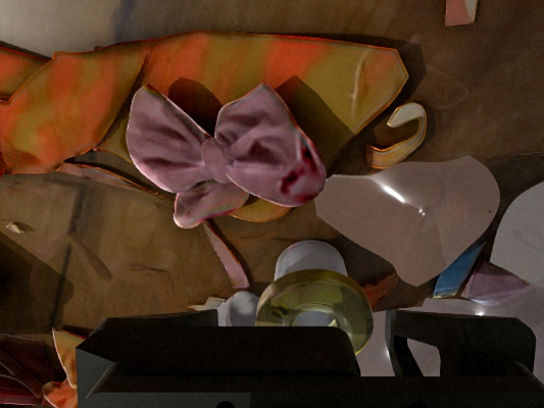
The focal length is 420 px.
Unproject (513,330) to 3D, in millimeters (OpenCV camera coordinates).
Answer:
(66, 35, 114)

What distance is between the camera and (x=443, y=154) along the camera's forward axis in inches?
8.32

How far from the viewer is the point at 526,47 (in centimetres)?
18.5

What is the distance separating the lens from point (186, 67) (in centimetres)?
19.0

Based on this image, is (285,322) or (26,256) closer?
(285,322)

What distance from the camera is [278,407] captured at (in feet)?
0.29

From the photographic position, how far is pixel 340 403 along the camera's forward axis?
0.09m

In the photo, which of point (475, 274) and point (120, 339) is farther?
point (475, 274)

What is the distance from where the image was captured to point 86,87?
0.19 meters

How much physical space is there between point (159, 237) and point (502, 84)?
192 millimetres

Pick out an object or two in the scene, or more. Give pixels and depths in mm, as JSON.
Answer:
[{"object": "pink fabric bow", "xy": [255, 146], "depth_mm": 180}, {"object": "curled offcut", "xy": [392, 152], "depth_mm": 203}]

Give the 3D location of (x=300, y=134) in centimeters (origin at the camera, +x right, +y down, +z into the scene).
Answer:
(1.2, -2.9, 17.8)

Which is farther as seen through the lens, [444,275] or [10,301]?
[10,301]

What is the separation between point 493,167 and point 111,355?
0.639 feet

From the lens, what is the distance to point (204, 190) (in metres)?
0.21

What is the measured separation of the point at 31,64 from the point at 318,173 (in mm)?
139

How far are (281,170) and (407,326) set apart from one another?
0.08 metres

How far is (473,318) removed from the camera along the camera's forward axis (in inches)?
4.62
